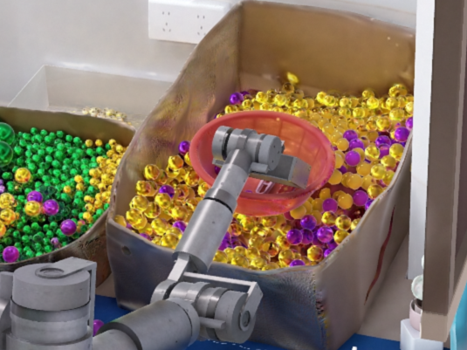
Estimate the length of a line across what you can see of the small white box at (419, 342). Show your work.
True size ≈ 7.6 cm
Edges: (400, 342), (443, 344)
Size in pixels = √((443 - 400)² + (344 - 342)²) = 43 px
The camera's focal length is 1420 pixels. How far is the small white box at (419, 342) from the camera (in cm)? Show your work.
Depth = focal length × true size / size in pixels = 1420 × 7.6 / 43 = 251.0 cm
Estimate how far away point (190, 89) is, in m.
2.769
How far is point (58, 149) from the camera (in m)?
2.752
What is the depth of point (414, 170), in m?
2.527
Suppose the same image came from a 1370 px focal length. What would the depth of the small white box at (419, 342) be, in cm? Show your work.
Depth = focal length × true size / size in pixels = 1370 × 7.6 / 43 = 242.1 cm
